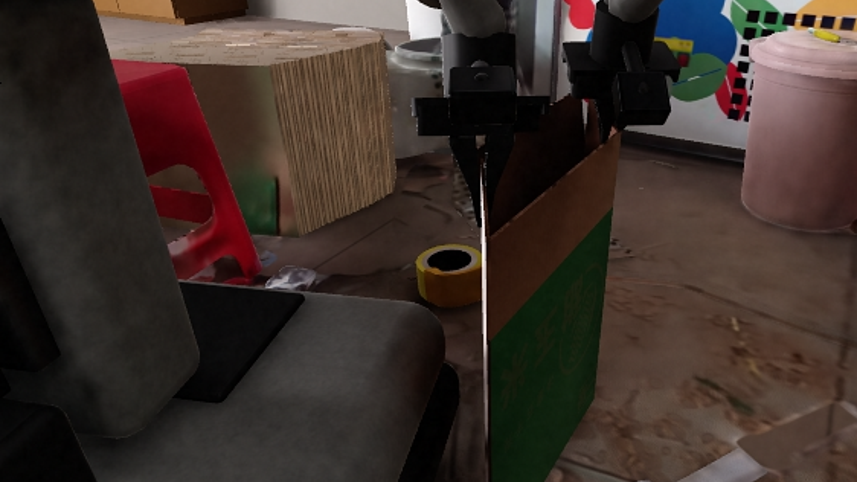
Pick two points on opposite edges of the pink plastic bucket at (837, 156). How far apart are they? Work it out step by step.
Real span ≈ 28.6 cm
Edge pixels: (789, 227), (829, 77)
Apparent span = √((829 − 789)² + (227 − 77)²) = 155 px
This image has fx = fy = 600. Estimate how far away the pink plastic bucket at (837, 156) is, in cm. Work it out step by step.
Depth = focal length × real span ÷ apparent span = 600 × 28.6 ÷ 155 = 110.7 cm
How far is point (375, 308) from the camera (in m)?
0.576
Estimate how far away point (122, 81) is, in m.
0.788
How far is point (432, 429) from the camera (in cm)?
56.6
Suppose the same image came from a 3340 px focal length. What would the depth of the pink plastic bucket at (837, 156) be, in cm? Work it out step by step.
Depth = focal length × real span ÷ apparent span = 3340 × 28.6 ÷ 155 = 616.3 cm
